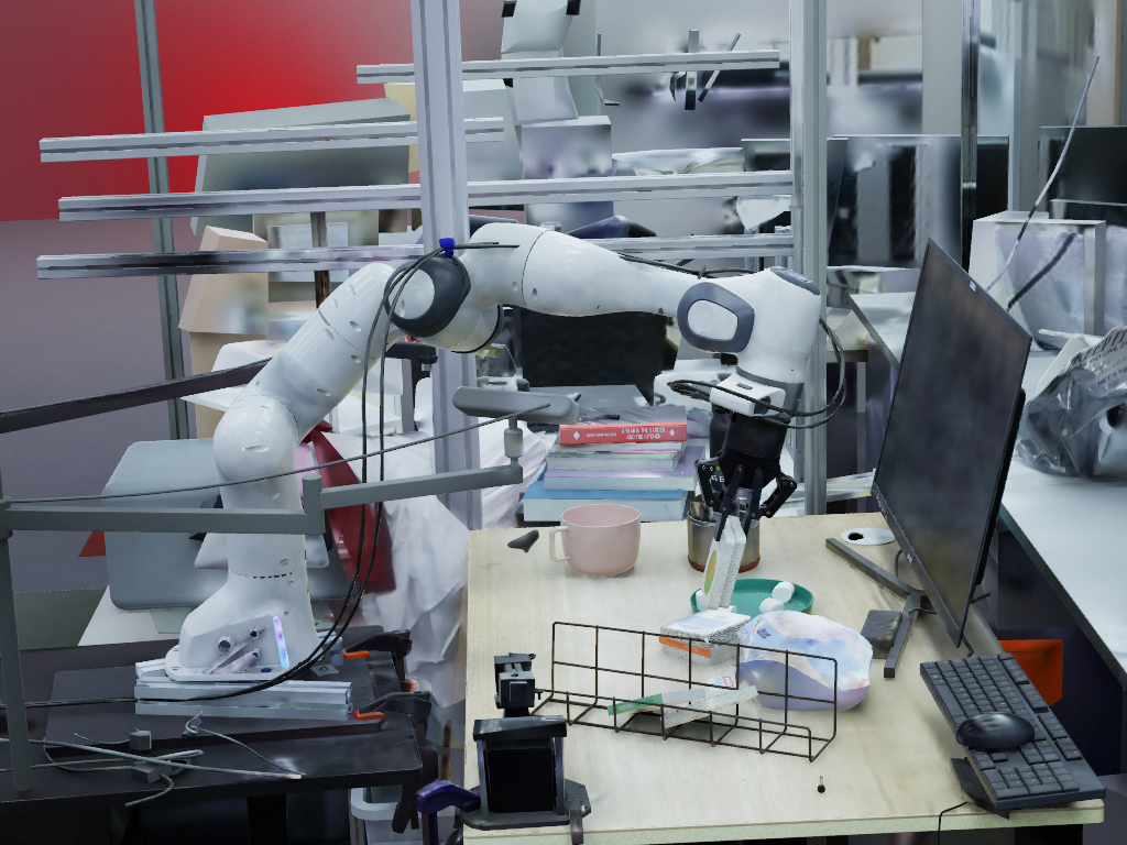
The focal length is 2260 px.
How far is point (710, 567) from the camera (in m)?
2.95
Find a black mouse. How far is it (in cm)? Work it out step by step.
Position in the image: (1013, 725)
Edge pixels: (956, 730), (1034, 730)
Size in the image = 1034 − 956 = 78 px
True size ≈ 9.1 cm
Depth = focal length × true size / size in the image = 2260 × 9.1 / 78 = 263.7 cm
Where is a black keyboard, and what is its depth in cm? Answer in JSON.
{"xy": [1056, 778], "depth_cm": 258.8}
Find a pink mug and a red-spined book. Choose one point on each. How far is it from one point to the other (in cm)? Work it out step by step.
Pink mug: pixel (590, 537), depth ≈ 353.4 cm
Red-spined book: pixel (649, 429), depth ≈ 400.1 cm
Offset across the image ≈ 20.0 cm
Depth offset = 400.1 − 353.4 = 46.7 cm
Straight-line distance = √(offset across the image² + depth offset²) = √(20.0² + 46.7²) = 50.8 cm
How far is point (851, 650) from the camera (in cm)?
300.1
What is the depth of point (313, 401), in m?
3.14
